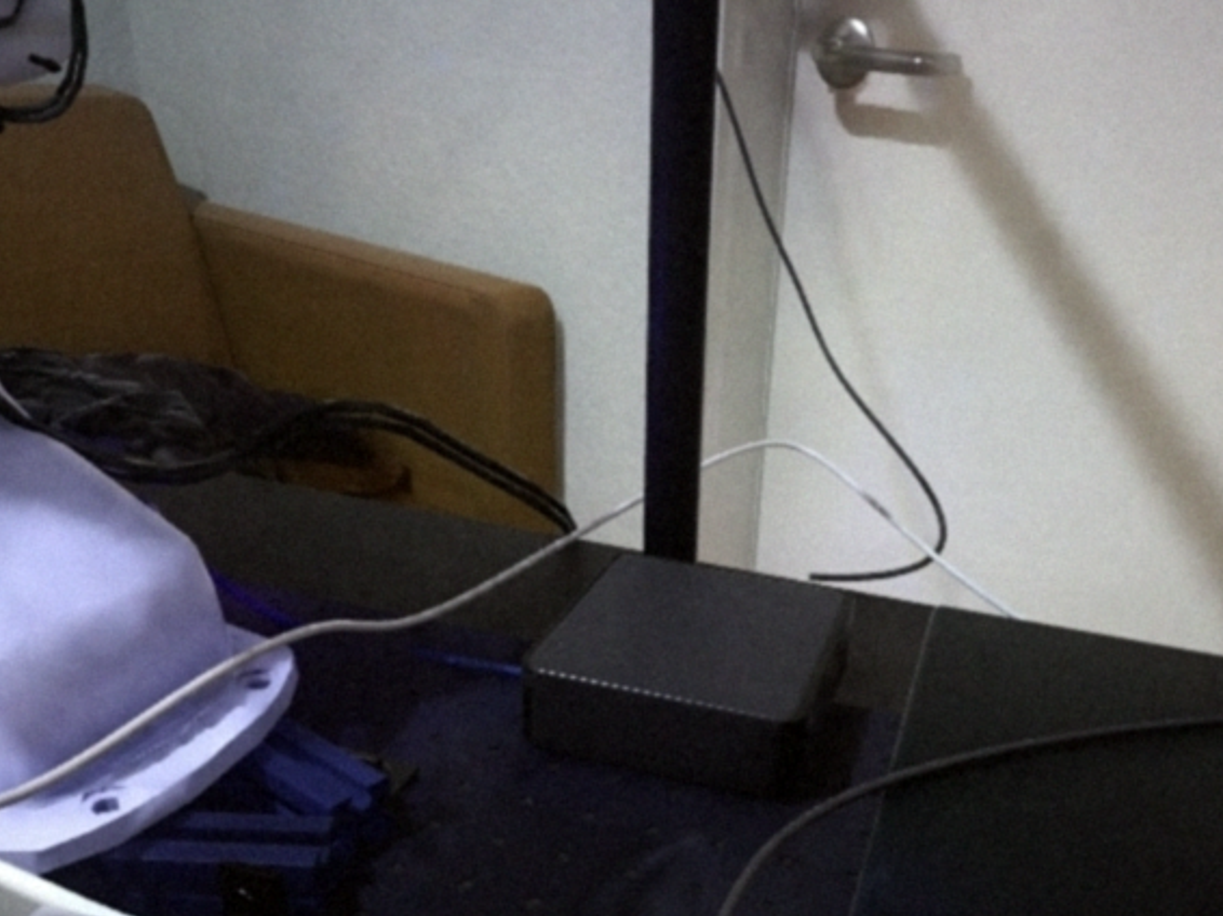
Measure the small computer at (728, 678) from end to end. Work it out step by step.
Physical size ≈ 12.1 cm
Opposite edges: (540, 638), (831, 700)
Apparent size = √((831 − 540)² + (700 − 638)²) = 298 px
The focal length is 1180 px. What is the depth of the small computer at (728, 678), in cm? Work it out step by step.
Distance from the camera = focal length × physical size / apparent size = 1180 × 12.1 / 298 = 47.9 cm
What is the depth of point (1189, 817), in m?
0.339
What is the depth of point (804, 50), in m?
1.199
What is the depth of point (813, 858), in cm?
42.9
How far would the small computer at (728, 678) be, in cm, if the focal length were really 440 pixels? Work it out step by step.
Distance from the camera = focal length × physical size / apparent size = 440 × 12.1 / 298 = 17.9 cm
